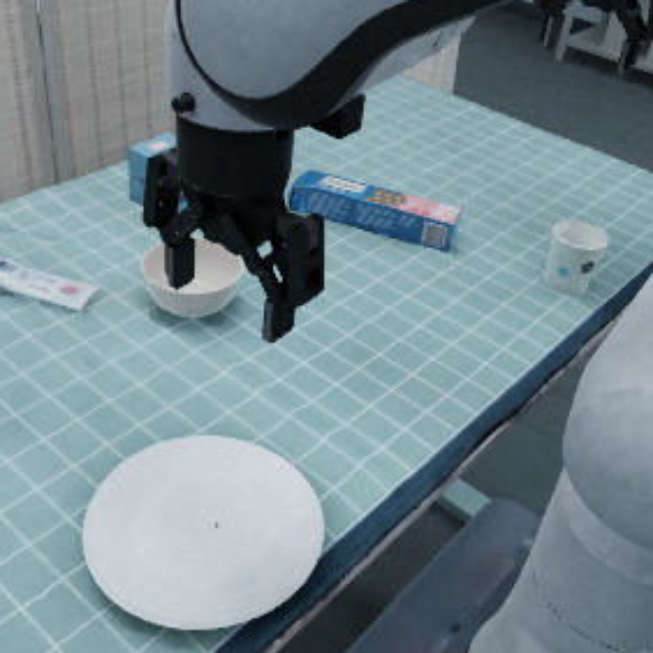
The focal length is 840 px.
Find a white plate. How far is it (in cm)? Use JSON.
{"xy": [188, 543], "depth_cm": 72.9}
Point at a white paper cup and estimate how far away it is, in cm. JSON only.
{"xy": [575, 258], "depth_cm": 106.5}
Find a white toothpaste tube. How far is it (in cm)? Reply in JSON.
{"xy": [31, 281], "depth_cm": 99.4}
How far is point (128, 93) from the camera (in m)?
1.60
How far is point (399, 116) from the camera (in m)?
1.52
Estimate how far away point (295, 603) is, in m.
0.70
